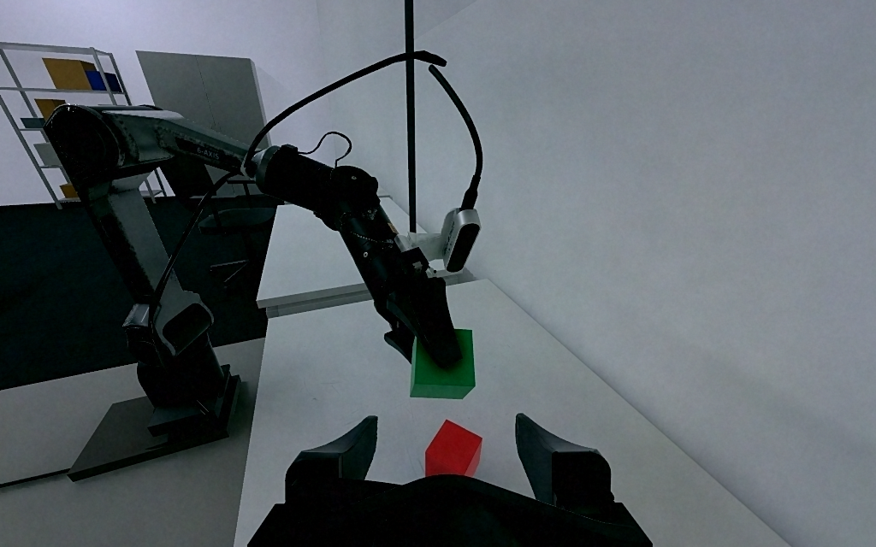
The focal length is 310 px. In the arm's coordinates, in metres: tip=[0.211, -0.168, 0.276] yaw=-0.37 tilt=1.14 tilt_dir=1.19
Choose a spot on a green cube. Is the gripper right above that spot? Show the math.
Green cube: at (451, 383)
Where the gripper would land: below the image
Error right in the image ~ 0.006 m
Error up in the image ~ 0.049 m
Image right, in the arm's axes = (cos(yaw), sin(yaw)) = (cos(-0.37), sin(-0.37)) = (0.932, -0.362)
Image up, in the arm's axes = (-sin(yaw), cos(yaw)) = (0.362, 0.932)
Move = error right * image right + error up * image up = 0.006 * (0.932, -0.362) + 0.049 * (0.362, 0.932) = (0.023, 0.043) m
New position = tip + move = (0.211, -0.168) + (0.023, 0.043) = (0.234, -0.125) m
Distance to move = sqrt(0.023**2 + 0.043**2) = 0.049 m
Lined up (within 0.02 m)? 0.049 >= 0.02, so no
